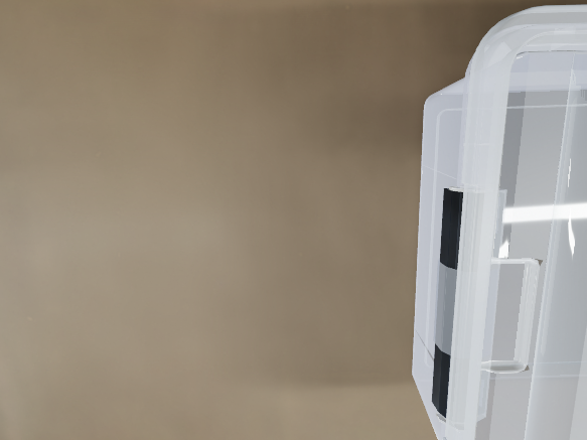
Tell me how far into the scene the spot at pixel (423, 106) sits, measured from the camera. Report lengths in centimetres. 40.5 centimetres
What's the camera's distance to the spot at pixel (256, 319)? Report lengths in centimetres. 45.0 centimetres
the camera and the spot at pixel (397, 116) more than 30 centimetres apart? yep
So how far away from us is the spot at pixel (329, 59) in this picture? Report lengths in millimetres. 391 millimetres
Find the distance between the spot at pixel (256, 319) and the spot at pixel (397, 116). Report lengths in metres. 0.282 metres
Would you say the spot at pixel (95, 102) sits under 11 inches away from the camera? nope
